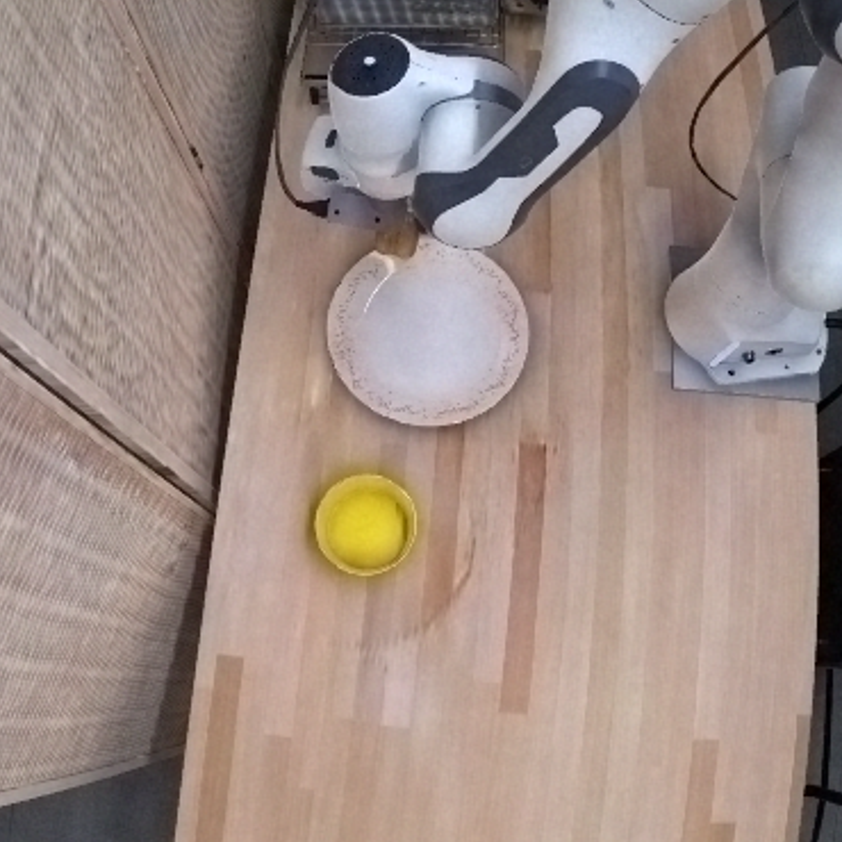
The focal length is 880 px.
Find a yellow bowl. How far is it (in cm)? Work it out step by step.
Pixel: (367, 513)
Edges: (330, 560), (401, 489)
Apparent size = sqrt((401 - 330)**2 + (560 - 489)**2) = 100 px
Real size ~ 11.8 cm
Distance = focal length * real size / apparent size = 880 * 11.8 / 100 = 103.8 cm
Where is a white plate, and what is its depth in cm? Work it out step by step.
Pixel: (424, 360)
Edges: (328, 331), (527, 331)
Apparent size = 527 - 328 = 199 px
Real size ~ 25.2 cm
Distance = focal length * real size / apparent size = 880 * 25.2 / 199 = 111.4 cm
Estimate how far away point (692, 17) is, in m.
0.511
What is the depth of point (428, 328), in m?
1.105
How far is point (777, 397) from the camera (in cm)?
100.2
